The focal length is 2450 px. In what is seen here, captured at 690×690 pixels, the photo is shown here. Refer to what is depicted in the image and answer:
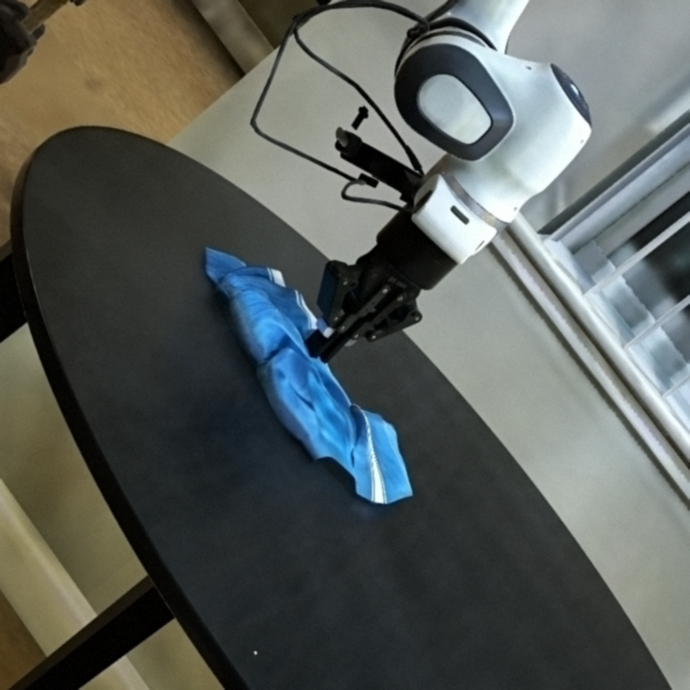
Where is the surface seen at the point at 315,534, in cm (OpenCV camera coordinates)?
(-2.5, 16.4, 213.0)

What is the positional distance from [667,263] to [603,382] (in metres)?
0.210

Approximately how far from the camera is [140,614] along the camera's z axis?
2.832 m

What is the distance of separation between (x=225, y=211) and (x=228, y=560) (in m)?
0.681

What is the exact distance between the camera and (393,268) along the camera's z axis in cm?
228.5

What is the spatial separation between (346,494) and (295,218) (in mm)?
981

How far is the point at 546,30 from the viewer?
3.083m

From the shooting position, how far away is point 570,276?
308.7 cm

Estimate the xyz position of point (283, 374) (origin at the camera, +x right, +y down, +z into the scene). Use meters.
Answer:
(-0.057, 0.027, 2.272)

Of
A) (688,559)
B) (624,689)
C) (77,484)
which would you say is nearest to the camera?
(624,689)

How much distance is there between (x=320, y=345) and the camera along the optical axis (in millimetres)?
2338

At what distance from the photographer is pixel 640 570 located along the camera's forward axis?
10.071 ft

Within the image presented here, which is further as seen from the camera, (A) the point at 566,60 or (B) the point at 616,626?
(A) the point at 566,60

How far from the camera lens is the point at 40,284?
6.533ft

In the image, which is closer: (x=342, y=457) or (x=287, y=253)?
(x=342, y=457)

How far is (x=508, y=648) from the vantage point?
2.353 meters

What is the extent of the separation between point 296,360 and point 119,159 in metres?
0.271
